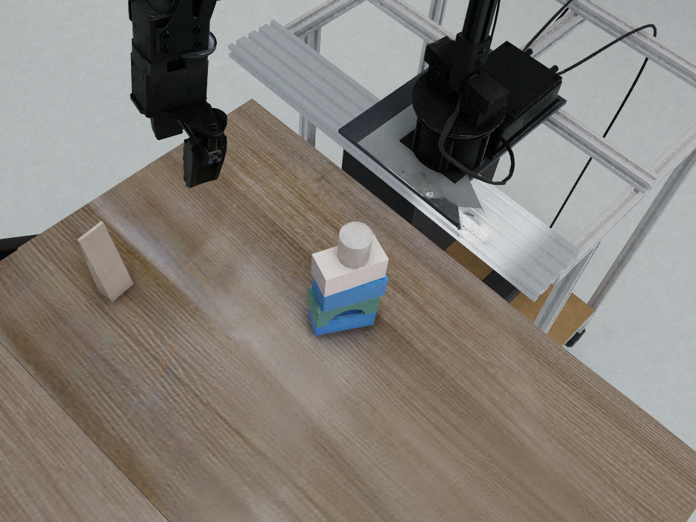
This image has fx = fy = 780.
the depth at the blue block at <351, 294>? Report lengths in cm. Reply in plain English.
I'd estimate 69.9 centimetres.
What distance is the natural wood cylinder at <356, 241> from the camera at? Report lengths in cm. Reply in plain English.
Looks like 64.7 centimetres.
Work out which of the spot at <680, 154> and the green block at <317, 317> is closer to the camera. Reply in plain English.
The green block at <317, 317> is the nearer one.
which of the natural wood wedge block at <100, 251> and the spot at <249, 131> does the camera see from farther away
Reply in plain English.
Farther: the spot at <249, 131>
Between the spot at <557, 437> and the spot at <400, 1>, how much farther out is the latter? Report lengths in cm. Reply in plain English.
Depth difference is 33.7 centimetres.
I'd like the distance from the camera to the spot at <393, 233>. Report lengths in cm. Reply in plain English.
Maybe 84.0 centimetres.
is the spot at <60, 421> behind the spot at <523, 421> depth-wise
No.
